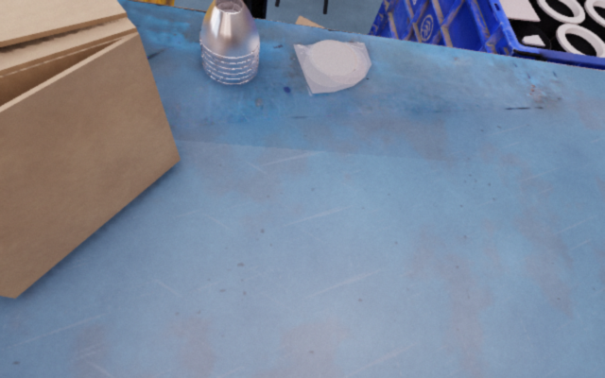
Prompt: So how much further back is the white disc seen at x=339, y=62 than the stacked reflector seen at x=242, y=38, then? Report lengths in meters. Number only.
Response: 0.088

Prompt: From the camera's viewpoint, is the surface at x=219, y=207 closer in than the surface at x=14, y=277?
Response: Nope

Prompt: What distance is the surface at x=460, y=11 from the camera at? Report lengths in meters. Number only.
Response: 0.748

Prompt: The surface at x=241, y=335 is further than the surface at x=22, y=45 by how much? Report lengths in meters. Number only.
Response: 0.115

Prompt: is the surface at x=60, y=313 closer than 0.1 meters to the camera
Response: Nope

